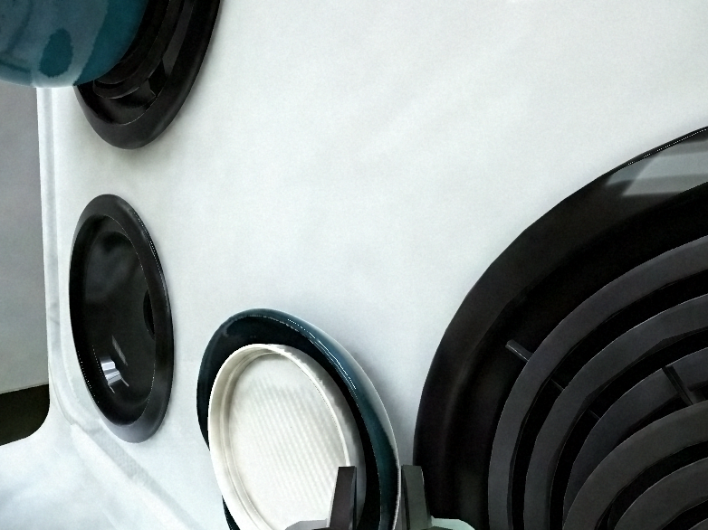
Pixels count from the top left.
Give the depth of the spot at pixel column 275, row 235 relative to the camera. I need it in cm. 23.5cm
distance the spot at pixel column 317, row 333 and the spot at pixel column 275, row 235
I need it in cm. 7.0cm
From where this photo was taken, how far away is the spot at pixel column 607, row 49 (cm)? 13.0cm
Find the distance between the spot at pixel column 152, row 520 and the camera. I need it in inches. 13.6in
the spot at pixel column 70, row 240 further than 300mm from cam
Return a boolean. true
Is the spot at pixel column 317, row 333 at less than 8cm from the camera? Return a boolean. false
